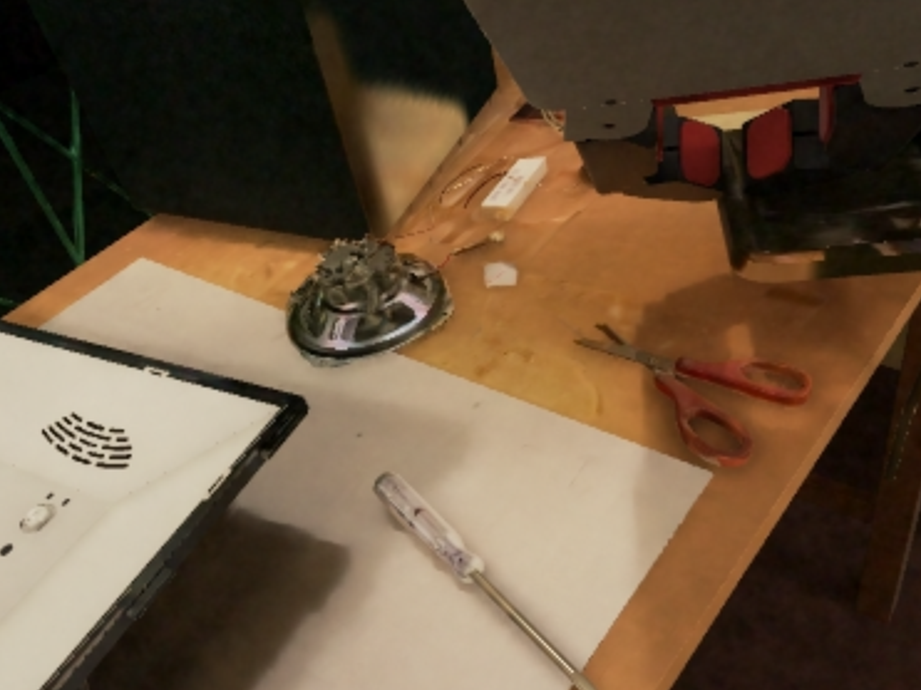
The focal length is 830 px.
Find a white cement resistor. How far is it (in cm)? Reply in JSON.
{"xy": [505, 209], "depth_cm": 65.2}
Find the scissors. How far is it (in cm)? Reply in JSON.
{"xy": [723, 371], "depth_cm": 47.3}
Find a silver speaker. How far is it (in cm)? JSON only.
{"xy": [413, 304], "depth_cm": 57.9}
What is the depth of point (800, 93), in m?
0.71
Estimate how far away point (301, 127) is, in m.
0.61
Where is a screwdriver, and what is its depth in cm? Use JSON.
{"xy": [433, 524], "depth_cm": 42.1}
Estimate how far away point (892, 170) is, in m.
0.48
